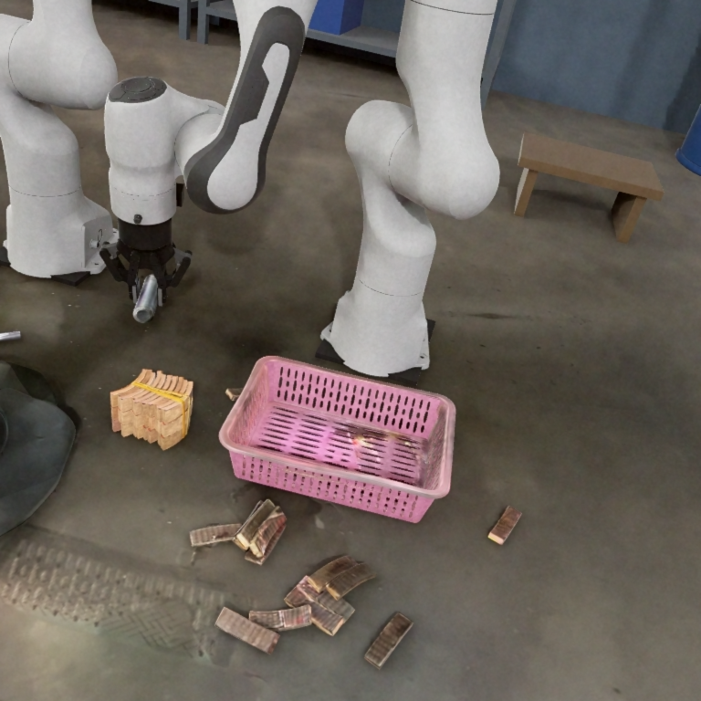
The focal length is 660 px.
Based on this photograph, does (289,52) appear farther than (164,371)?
No

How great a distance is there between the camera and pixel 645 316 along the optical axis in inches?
55.25

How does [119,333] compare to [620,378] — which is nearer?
[119,333]

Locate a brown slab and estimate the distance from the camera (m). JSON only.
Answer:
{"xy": [335, 622], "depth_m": 0.682}

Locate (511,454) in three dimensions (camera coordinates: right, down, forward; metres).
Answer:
(0.234, 0.150, 0.963)

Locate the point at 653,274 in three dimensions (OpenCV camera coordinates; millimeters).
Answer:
(730, -183, 1596)

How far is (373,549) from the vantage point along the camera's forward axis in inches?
30.70

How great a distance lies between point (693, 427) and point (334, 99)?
181.1 centimetres

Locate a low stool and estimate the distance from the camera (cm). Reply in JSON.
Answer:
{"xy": [536, 153], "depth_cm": 172.1}

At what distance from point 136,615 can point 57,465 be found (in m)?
0.228

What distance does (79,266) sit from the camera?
1.151 meters

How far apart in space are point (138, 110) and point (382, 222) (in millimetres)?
355

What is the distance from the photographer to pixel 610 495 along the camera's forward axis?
926mm

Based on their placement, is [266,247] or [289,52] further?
[266,247]

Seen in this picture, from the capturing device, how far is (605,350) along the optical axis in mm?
1257

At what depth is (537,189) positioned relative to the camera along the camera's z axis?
197.7 centimetres

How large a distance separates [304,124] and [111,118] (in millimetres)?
1384

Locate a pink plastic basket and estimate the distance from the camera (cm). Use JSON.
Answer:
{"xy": [268, 376], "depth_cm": 94.9}

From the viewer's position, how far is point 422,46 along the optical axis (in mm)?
801

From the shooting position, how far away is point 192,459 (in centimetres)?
85.0

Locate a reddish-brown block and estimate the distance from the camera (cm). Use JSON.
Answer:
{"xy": [495, 534], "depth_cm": 81.6}
